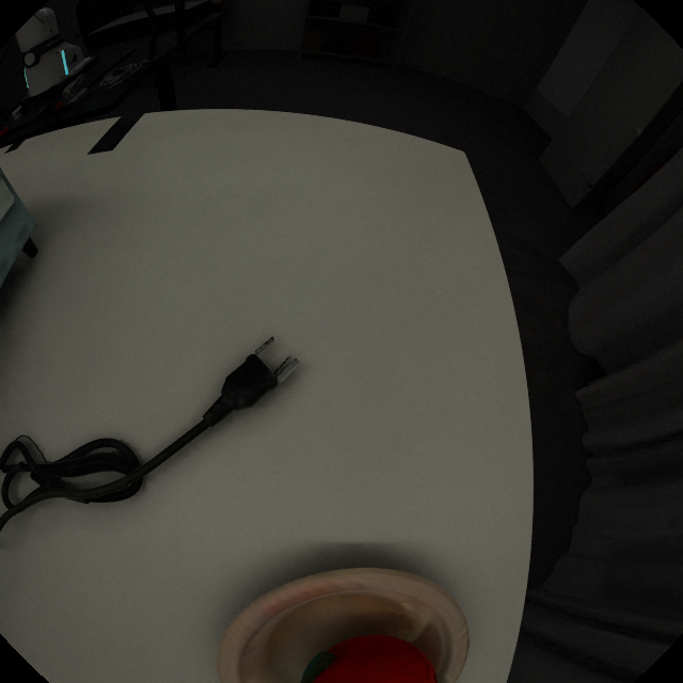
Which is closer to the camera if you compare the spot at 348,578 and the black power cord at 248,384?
the spot at 348,578
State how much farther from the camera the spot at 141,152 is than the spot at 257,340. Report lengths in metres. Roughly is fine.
roughly 0.06 m
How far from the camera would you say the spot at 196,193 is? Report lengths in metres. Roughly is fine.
roughly 0.27 m
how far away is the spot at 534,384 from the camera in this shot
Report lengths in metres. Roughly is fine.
roughly 1.19 m
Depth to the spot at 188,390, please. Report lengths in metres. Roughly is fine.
roughly 0.20 m
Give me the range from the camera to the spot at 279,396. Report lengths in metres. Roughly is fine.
roughly 0.21 m
